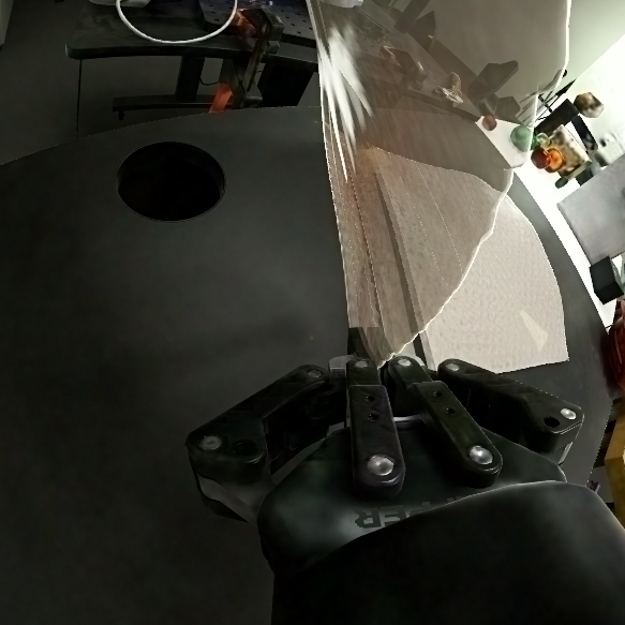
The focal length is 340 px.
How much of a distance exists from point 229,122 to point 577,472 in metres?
0.479

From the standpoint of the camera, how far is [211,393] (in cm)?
16.3

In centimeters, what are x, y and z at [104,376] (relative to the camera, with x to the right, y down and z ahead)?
(-10.0, 3.1, 14.3)

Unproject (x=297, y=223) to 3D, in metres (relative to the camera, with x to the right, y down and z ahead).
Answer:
(-0.010, -0.060, 0.227)

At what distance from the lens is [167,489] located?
0.445ft

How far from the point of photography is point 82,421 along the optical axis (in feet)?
0.427

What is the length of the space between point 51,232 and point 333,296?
6.98 inches

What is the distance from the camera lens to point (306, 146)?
0.264 meters

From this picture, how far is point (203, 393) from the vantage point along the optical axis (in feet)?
0.527

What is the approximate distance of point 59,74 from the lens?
1.022 m

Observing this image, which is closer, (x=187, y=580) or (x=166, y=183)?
(x=187, y=580)

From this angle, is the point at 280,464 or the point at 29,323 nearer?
the point at 280,464

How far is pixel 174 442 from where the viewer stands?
0.478 feet

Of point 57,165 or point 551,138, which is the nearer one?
point 57,165

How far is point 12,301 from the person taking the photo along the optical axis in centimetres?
13.2

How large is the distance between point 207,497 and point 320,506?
0.129ft

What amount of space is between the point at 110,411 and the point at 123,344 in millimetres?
34
